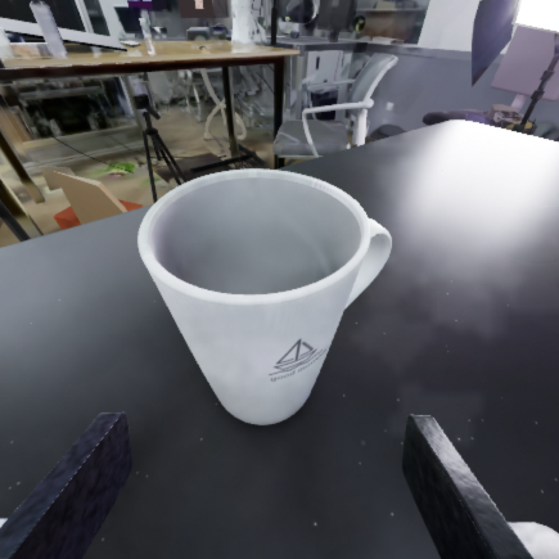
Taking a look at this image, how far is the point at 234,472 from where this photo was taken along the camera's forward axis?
0.154 m

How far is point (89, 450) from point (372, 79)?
164.3 cm

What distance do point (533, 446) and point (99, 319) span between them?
0.303 meters

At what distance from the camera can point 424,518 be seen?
0.077 meters

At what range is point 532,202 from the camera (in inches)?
13.86

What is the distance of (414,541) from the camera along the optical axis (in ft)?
0.451

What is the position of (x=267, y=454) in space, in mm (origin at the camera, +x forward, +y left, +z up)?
(160, 6, -94)

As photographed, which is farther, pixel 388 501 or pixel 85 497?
pixel 388 501

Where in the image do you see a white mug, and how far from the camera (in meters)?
[240,289], 0.179 meters

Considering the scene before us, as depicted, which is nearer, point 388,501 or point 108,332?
point 388,501

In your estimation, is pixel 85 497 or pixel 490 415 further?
pixel 490 415

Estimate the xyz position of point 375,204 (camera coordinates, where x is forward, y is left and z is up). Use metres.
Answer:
(0.343, -0.127, 0.105)

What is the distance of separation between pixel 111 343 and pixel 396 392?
204 mm

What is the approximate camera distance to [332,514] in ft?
0.471

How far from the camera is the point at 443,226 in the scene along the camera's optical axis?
311mm

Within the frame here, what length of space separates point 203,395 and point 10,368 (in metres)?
0.136

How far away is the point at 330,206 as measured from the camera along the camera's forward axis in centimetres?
12.2

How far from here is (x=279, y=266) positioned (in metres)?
0.168
